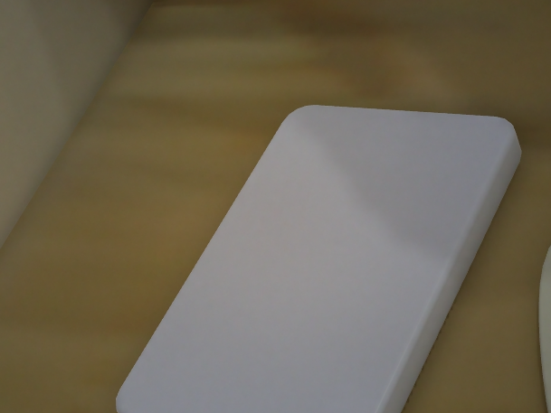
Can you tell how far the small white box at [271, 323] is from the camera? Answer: 37.5 centimetres
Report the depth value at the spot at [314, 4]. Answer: 48.5 centimetres
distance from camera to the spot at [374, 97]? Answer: 44.2 centimetres
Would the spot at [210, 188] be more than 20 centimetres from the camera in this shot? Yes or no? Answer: yes
